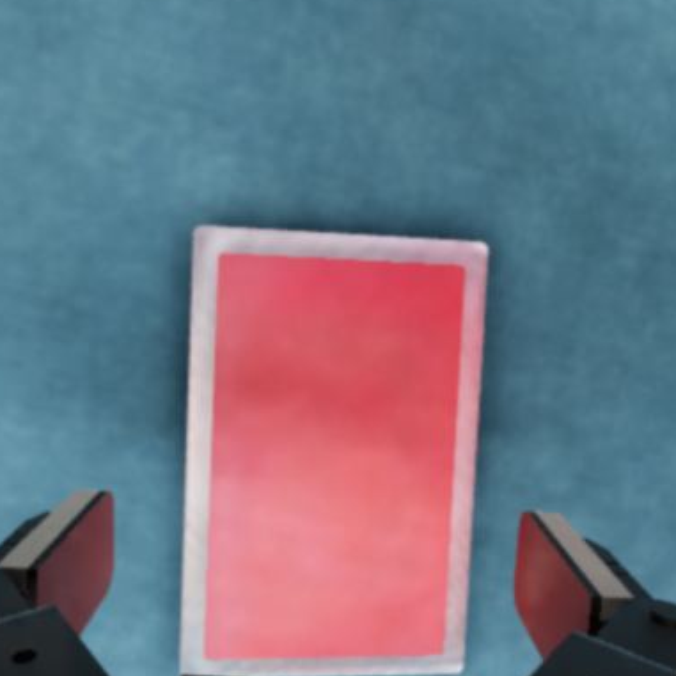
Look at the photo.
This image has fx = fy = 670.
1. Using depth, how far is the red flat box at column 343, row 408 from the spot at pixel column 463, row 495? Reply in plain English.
It comes to 4.4 cm.
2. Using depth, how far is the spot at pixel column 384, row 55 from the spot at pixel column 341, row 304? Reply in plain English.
It comes to 6.8 cm.
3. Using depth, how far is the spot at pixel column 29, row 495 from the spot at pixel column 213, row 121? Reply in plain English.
It comes to 11.4 cm.
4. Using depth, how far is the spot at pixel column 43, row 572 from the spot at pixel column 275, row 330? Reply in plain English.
It comes to 8.8 cm.
